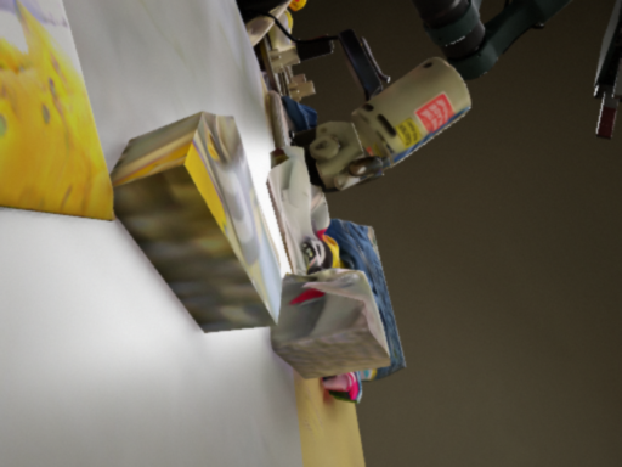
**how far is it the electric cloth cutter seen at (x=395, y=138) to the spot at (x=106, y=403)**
57.2 cm.

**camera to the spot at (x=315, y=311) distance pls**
50.5 cm.

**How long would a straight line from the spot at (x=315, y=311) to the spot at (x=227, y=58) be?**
25.2 cm.

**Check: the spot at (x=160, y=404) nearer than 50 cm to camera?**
Yes.

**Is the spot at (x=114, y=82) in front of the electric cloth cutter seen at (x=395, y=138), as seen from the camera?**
Yes.

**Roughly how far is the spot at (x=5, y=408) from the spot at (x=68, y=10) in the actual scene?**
16.8 cm.

